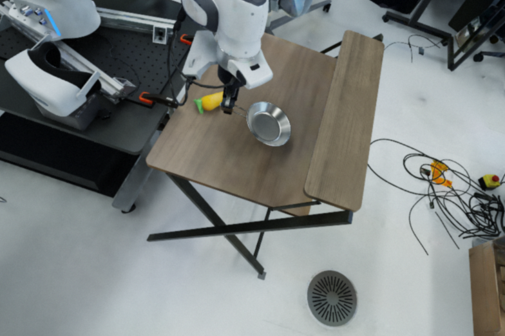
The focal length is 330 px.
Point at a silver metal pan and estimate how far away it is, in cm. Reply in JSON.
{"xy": [277, 130], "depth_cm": 94.7}
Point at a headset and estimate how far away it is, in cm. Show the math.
Position in the image: (38, 64)
Edge pixels: (29, 49), (83, 102)
Span in pixels = sqrt((83 - 29)**2 + (102 - 49)**2) = 76 px
Physical span ~ 16.8 cm
Depth = focal length * physical span / span in pixels = 330 * 16.8 / 76 = 72.9 cm
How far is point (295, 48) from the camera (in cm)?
119.0
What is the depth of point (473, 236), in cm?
176.5
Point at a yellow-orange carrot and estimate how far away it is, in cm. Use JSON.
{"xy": [212, 100], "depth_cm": 94.8}
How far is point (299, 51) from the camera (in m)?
1.186
